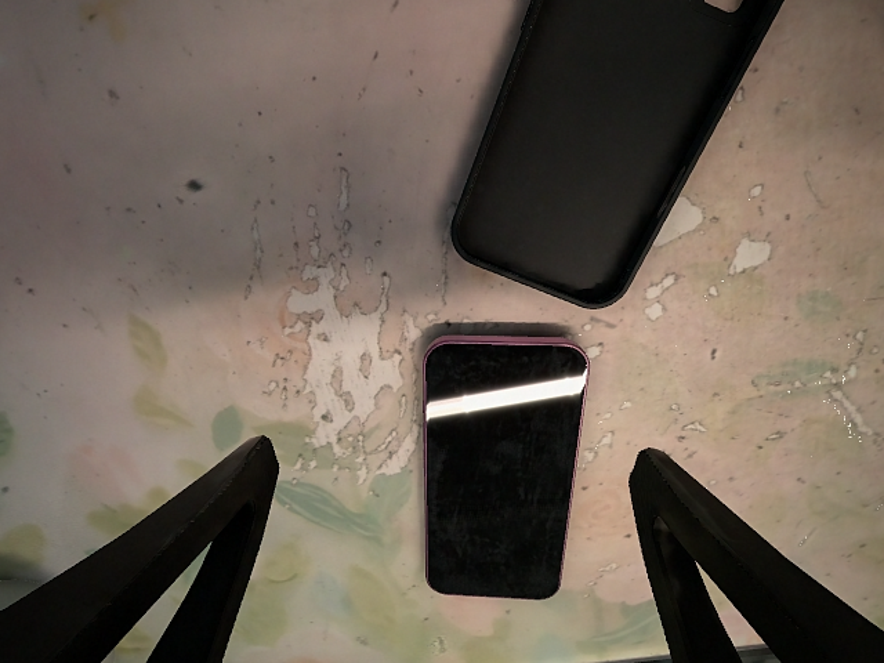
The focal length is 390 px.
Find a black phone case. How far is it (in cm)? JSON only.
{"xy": [622, 101], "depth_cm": 14.1}
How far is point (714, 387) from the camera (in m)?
0.176
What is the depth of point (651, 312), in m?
0.168
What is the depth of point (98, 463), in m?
0.205
